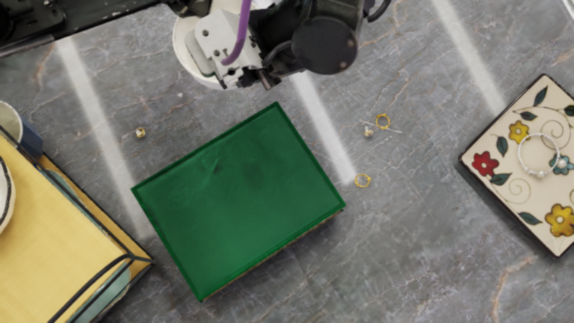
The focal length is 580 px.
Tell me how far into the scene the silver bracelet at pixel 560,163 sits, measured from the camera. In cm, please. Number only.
87.6

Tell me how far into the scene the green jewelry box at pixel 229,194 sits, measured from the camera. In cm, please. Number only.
75.7

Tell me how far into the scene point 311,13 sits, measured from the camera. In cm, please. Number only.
47.0

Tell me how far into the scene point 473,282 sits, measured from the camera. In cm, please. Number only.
84.9

